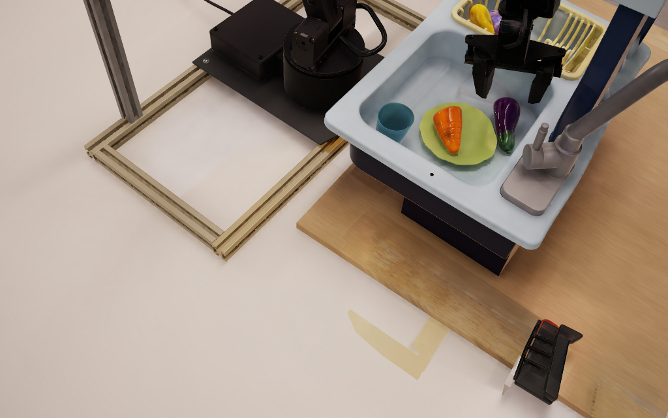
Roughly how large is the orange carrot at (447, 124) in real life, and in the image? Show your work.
True span ≈ 4.5 cm
Opposite edges: (447, 107), (447, 149)
Span in pixels = 149 − 107 = 42 px
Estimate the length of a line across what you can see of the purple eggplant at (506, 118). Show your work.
True span ≈ 6.4 cm
Opposite edges: (506, 97), (506, 153)
Span in pixels = 153 − 97 = 56 px
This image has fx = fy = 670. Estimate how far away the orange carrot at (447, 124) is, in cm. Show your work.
Distance from the camera = focal length × true span ÷ span in pixels = 670 × 4.5 ÷ 42 = 71.8 cm
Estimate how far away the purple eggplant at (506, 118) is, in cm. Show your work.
Distance from the camera = focal length × true span ÷ span in pixels = 670 × 6.4 ÷ 56 = 76.6 cm
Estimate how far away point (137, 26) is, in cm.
96.5
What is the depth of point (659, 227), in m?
0.787
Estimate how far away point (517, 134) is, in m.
0.747
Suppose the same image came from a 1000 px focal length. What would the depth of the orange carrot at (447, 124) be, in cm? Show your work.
Distance from the camera = focal length × true span ÷ span in pixels = 1000 × 4.5 ÷ 42 = 107.1 cm
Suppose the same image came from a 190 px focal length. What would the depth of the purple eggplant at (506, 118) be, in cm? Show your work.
Distance from the camera = focal length × true span ÷ span in pixels = 190 × 6.4 ÷ 56 = 21.7 cm
